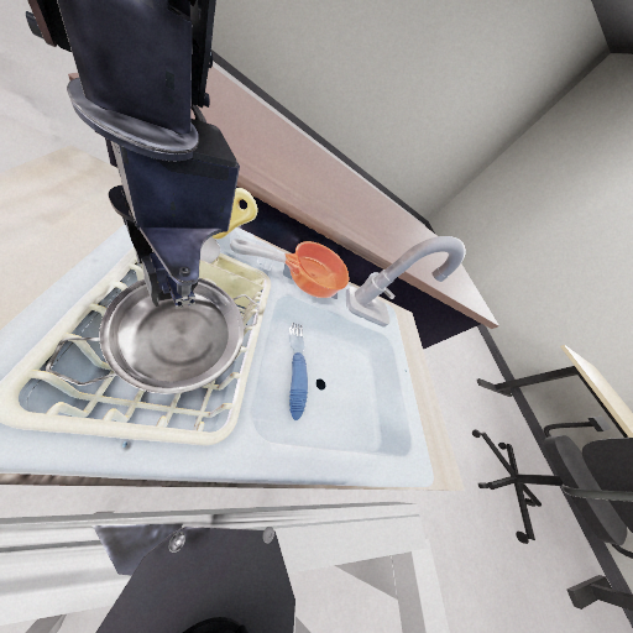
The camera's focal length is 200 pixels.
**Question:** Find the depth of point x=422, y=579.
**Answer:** That's 262 mm.

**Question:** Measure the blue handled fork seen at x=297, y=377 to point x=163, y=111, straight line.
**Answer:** 239 mm or so.

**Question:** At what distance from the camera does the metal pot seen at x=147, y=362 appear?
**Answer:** The metal pot seen at x=147, y=362 sits about 169 mm away.

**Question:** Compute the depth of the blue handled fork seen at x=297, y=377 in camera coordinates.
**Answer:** Depth: 256 mm.

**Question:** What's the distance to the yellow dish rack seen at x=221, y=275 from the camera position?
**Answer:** It's 232 mm away.

